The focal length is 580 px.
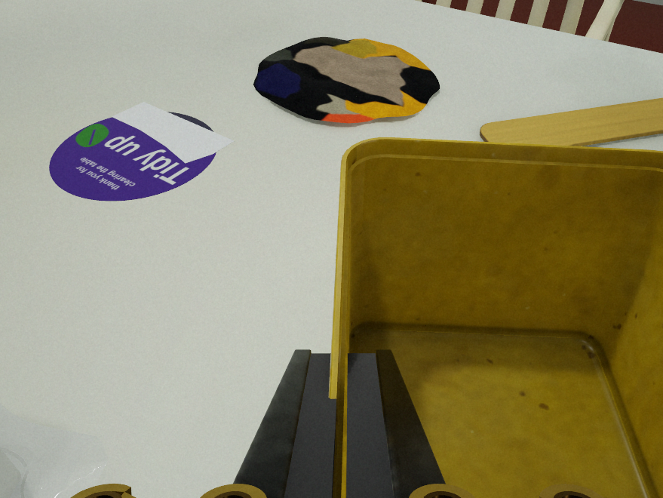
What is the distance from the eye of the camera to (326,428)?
0.114m

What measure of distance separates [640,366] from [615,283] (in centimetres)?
3.6

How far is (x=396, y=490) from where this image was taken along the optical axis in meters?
0.092

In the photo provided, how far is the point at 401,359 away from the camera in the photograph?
0.258m

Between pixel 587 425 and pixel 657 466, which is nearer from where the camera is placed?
pixel 657 466

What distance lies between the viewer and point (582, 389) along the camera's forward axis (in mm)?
248

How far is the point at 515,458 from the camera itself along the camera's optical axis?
0.224m

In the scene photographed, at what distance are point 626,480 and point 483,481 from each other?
0.182 ft

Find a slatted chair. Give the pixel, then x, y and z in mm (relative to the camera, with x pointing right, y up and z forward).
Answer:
[609,16], at (451, 377, 933)

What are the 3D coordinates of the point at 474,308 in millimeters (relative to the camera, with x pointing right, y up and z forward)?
(64, -27, 259)

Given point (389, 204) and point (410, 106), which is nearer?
point (389, 204)

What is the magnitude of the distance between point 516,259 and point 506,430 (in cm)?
7.0

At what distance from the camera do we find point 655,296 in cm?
22.1

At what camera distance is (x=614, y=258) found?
237mm

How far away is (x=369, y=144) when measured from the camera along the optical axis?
207mm

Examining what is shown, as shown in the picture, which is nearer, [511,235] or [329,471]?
[329,471]

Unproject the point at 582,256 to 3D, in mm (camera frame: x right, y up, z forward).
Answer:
(104, -3, 238)
